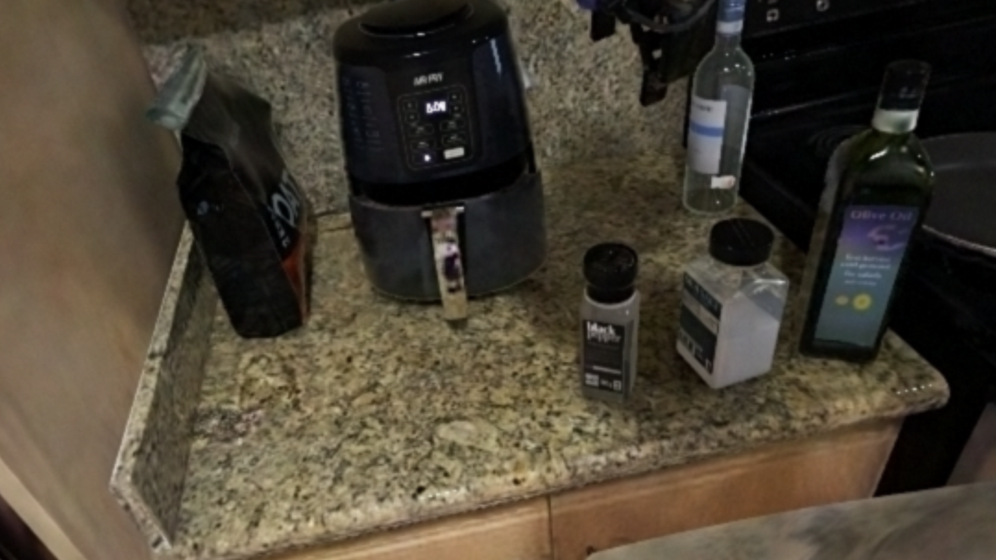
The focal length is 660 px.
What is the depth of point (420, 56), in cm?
75.1
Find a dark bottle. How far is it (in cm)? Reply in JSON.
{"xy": [854, 281], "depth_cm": 64.3}
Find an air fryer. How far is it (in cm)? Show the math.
Position in the image: (414, 98)
Opposite edges: (334, 102), (522, 78)
Apparent span = sqrt((522 - 334)^2 + (102 - 78)^2) = 190 px
True span ≈ 23.5 cm
Depth = focal length * true span / apparent span = 660 * 23.5 / 190 = 81.6 cm
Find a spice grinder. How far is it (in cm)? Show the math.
Position in the image: (601, 366)
Opposite edges: (580, 343), (637, 347)
Apparent span = sqrt((637 - 580)^2 + (347 - 343)^2) = 57 px
True span ≈ 5.8 cm
Depth = focal length * true span / apparent span = 660 * 5.8 / 57 = 67.2 cm
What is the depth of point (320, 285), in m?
0.977
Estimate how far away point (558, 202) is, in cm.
105.5
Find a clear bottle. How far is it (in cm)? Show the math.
Position in the image: (716, 137)
Opposite edges: (707, 214), (729, 37)
Apparent span = sqrt((729 - 707)^2 + (214 - 37)^2) = 178 px
True span ≈ 24.2 cm
Depth = focal length * true span / apparent span = 660 * 24.2 / 178 = 89.7 cm
